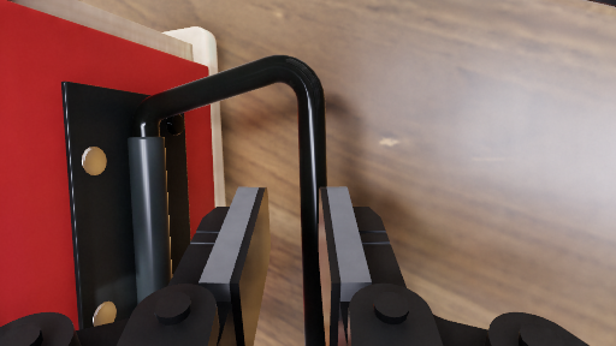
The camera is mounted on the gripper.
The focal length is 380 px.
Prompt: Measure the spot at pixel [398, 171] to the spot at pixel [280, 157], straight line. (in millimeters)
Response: The distance is about 50 millimeters.

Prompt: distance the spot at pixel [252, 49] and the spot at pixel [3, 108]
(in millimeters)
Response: About 99 millimeters, straight-line.

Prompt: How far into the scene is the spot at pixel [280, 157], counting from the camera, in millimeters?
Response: I'd estimate 164 millimeters.

